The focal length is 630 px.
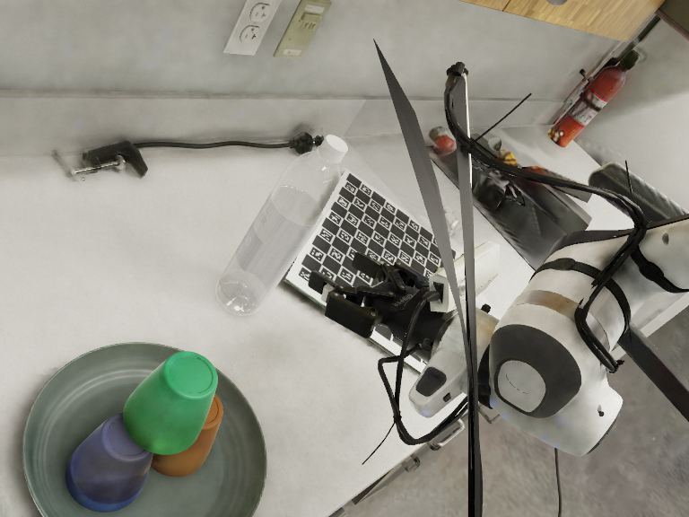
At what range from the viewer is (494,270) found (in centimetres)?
69.1

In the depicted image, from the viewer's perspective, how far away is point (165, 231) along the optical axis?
0.91m

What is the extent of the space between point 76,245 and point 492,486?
1768 mm

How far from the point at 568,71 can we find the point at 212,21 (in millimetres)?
1450

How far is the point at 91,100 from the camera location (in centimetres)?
86.9

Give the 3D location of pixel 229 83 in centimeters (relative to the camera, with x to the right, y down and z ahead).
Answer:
(-19.1, -28.9, 104.3)

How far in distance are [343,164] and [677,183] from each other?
4.484ft

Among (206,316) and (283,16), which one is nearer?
(206,316)

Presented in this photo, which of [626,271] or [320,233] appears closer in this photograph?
[626,271]

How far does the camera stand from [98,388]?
2.253 feet

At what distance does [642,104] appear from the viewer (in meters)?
2.12

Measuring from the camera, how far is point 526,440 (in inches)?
94.50

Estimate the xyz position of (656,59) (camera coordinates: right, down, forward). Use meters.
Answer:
(1.025, -0.653, 2.071)

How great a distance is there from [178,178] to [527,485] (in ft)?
5.88

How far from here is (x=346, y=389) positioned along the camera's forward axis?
2.901 feet

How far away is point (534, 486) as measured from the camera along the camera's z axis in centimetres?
225.2

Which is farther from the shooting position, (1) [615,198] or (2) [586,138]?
(2) [586,138]
